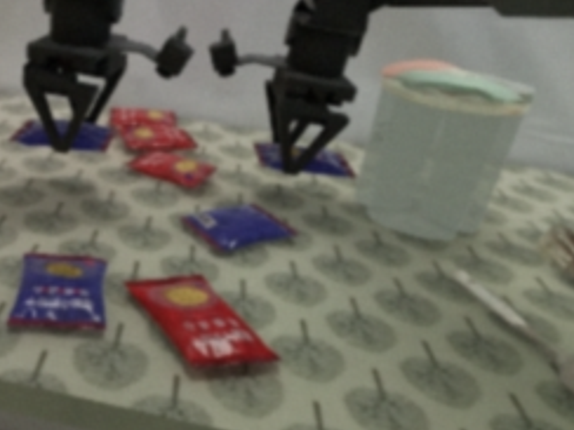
Seen from the camera, the spot at pixel (19, 43) lies at a depth of 33.6 inches.
In this photo, of the blue cookie packet @ (241, 226) and the spot at pixel (172, 22), the one closer to the camera is the blue cookie packet @ (241, 226).
Of the divided jar @ (455, 144) and the spot at pixel (41, 71), nearest the camera position is the spot at pixel (41, 71).
Measured in 3D, the distance from the divided jar @ (455, 144) to the blue cookie packet @ (241, 226) is 8.3 inches.
From the look of it, the spot at pixel (281, 71) is 24.9 inches from the camera.
The range from the camera to the spot at pixel (168, 66) is 21.1 inches.
From the spot at pixel (41, 71) to the spot at pixel (19, 43) it is 16.7 inches.
